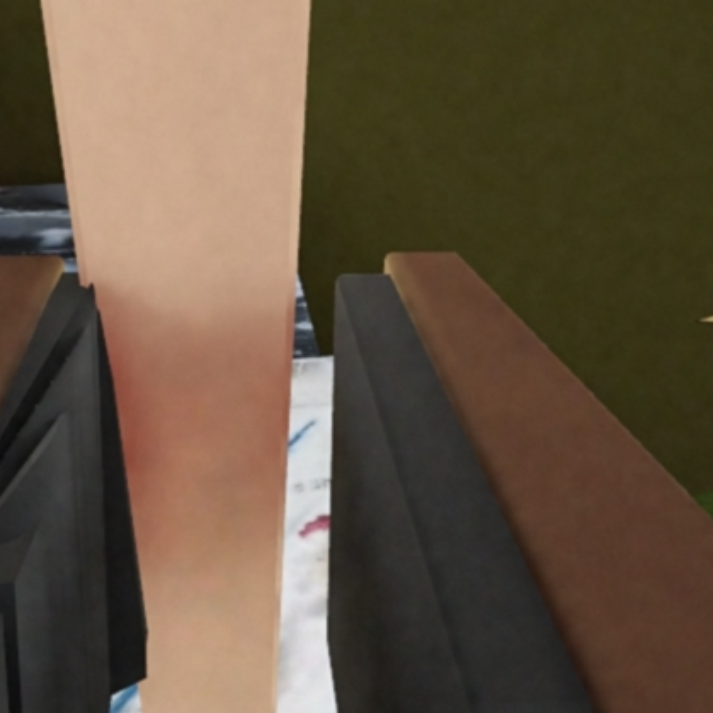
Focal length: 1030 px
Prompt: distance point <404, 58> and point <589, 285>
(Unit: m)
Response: About 0.225 metres.

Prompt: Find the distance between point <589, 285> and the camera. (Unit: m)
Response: About 0.721 metres.

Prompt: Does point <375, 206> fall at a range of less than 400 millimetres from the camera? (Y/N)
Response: N.

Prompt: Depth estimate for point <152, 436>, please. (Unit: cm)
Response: About 6.3 centimetres.

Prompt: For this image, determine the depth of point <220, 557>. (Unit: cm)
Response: About 7.3 centimetres.

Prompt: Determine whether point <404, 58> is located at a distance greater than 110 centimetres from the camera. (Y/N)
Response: N.

